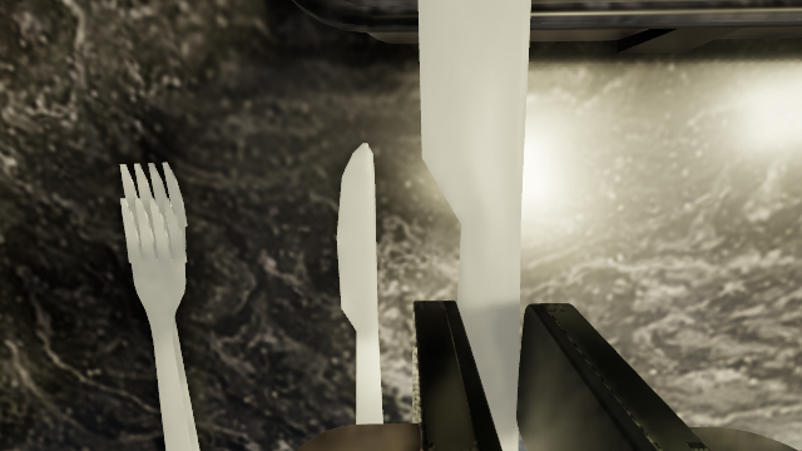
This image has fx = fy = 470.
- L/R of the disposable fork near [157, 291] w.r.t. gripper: left
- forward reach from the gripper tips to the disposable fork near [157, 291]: 4.3 inches
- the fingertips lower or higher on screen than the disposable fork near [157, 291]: lower
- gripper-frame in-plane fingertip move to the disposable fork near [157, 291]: 4.4 inches left, 1.2 inches down
